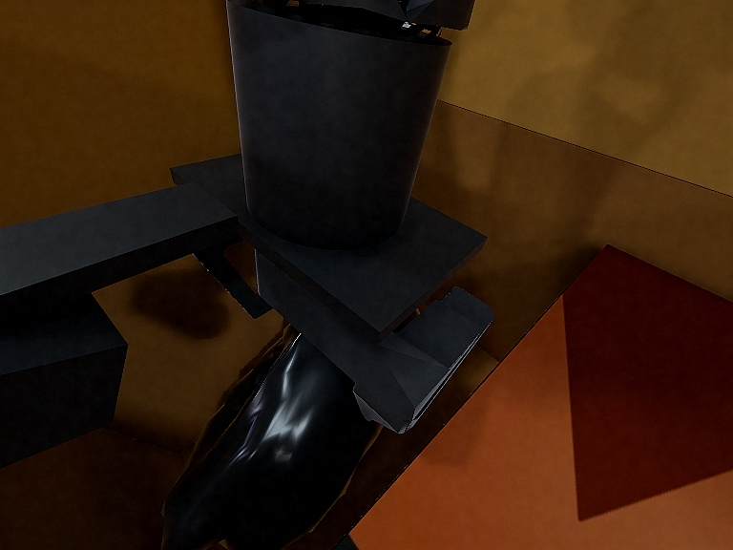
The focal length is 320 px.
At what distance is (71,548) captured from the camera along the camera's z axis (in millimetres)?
136

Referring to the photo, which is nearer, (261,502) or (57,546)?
(57,546)

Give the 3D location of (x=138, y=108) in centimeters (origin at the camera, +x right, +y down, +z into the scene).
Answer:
(-9.6, -7.0, 13.3)

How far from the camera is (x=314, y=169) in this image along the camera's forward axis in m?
0.079

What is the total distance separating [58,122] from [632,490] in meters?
0.237

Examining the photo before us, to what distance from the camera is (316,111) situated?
0.070 metres

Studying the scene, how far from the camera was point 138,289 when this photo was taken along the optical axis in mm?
174

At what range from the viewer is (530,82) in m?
0.158

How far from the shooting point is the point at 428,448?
0.111m

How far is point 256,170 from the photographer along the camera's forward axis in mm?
88

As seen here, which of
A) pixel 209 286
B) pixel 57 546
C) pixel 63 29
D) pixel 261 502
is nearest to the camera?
pixel 63 29

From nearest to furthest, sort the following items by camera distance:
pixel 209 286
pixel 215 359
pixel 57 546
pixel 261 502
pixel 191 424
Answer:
pixel 57 546, pixel 261 502, pixel 209 286, pixel 215 359, pixel 191 424

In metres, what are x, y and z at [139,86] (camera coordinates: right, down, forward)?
(-0.093, -0.078, 0.130)

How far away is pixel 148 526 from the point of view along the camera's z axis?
186mm

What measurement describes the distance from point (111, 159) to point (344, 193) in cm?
12.0

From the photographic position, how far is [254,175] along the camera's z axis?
89 millimetres

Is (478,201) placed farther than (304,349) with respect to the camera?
Yes

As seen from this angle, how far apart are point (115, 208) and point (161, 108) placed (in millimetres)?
95

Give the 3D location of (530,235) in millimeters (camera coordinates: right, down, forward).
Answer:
(102, -25, 197)

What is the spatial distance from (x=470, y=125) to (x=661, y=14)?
8.4 cm

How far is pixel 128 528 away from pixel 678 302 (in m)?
0.296

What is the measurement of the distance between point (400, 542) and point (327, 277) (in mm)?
84

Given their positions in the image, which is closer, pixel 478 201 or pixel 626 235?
pixel 626 235
